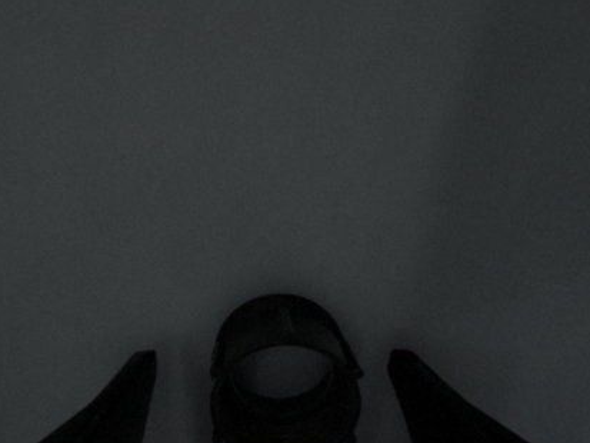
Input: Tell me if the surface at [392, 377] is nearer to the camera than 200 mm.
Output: Yes.
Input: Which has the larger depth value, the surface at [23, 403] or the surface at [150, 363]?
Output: The surface at [23, 403].
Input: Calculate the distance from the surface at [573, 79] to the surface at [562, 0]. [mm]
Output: About 26 mm.
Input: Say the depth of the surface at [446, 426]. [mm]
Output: About 82 mm.
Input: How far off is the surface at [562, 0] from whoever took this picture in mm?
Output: About 117 mm.
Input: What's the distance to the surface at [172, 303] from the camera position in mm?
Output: About 116 mm.
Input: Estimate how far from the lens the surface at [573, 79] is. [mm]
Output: About 123 mm.
